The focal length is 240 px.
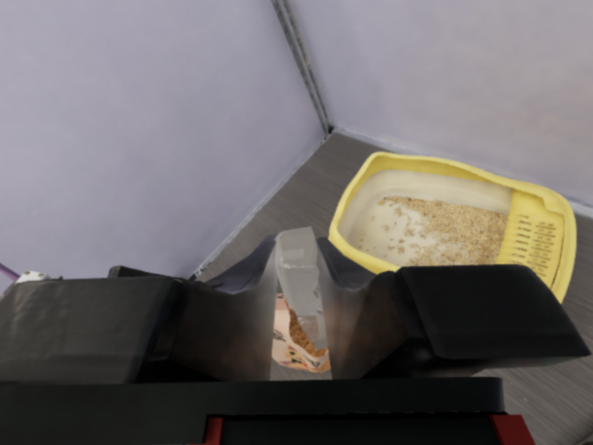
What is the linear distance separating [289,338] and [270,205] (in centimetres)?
50.0

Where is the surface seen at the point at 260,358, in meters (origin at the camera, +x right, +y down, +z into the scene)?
(-0.012, 0.046, 0.083)

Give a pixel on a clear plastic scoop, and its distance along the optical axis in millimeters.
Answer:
[301,245], 121 millimeters

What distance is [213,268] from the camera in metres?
0.738

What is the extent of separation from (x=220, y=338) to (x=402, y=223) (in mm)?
582

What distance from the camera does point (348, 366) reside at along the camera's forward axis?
0.215ft

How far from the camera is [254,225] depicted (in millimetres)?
757

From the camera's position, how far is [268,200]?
806mm

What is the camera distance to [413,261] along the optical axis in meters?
0.513

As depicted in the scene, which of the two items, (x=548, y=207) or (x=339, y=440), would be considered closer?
(x=339, y=440)

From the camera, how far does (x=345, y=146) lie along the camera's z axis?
77.2 centimetres

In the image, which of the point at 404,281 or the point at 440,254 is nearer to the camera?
the point at 404,281

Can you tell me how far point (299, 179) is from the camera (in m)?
0.781

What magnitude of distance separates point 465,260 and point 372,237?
0.186m

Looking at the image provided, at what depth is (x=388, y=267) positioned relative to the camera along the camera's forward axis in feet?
1.278

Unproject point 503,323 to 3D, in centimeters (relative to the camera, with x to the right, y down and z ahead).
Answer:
(2.3, 1.1, 2.7)

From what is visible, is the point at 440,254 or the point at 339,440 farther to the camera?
the point at 440,254

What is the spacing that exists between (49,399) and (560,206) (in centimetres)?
56.1
